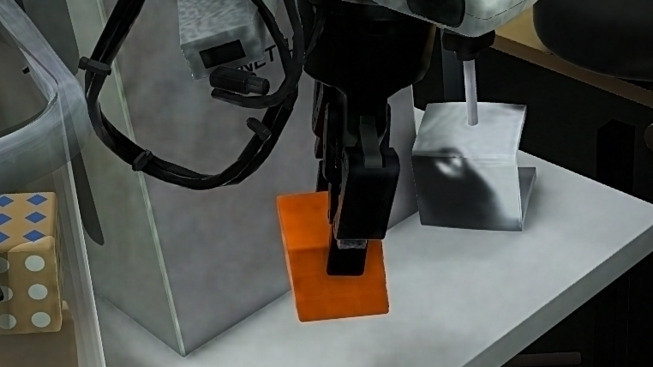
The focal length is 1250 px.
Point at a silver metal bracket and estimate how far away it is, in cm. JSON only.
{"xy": [464, 174], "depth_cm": 91.1}
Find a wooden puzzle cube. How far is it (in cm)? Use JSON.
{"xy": [33, 267], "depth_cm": 63.8}
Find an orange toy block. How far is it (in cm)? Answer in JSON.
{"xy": [299, 213], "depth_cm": 74.7}
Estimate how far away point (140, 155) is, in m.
0.66
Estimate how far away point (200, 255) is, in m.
0.84
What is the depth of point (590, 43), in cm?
89.8
